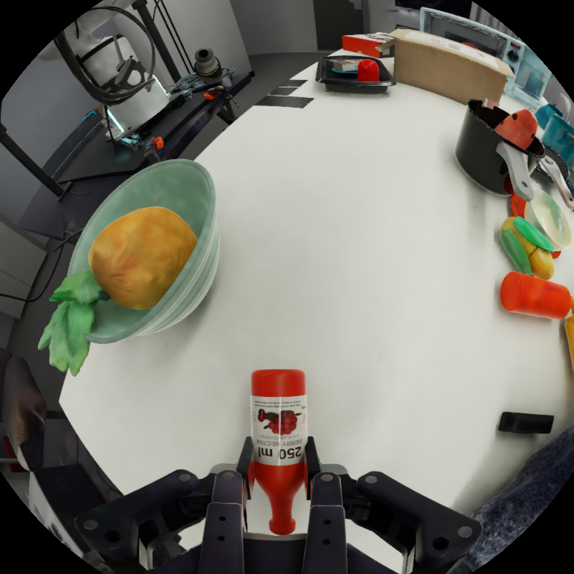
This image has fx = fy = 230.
> I wonder if the red toy at [531, 295] is further away from the camera than the brown cardboard box at [427, 68]. Reply YES or NO.
NO
> I wonder if the orange toy pineapple at [166, 244] is further away from the camera than the spot at pixel [323, 273]. Reply YES or NO.
NO
> I wonder if the spot at pixel [328, 110] is further away from the camera than the red bottle at [287, 413]. Reply YES or NO.
YES
> I wonder if the spot at pixel [150, 123] is further away from the camera than the spot at pixel [137, 320]. Reply YES or NO.
YES
> I wonder if the spot at pixel [507, 233] is further away from the camera than the black pot at [514, 164]. Reply YES or NO.
YES
> I wonder if the spot at pixel [193, 306] is further away from the camera than the spot at pixel [114, 292]. Reply YES or NO.
YES
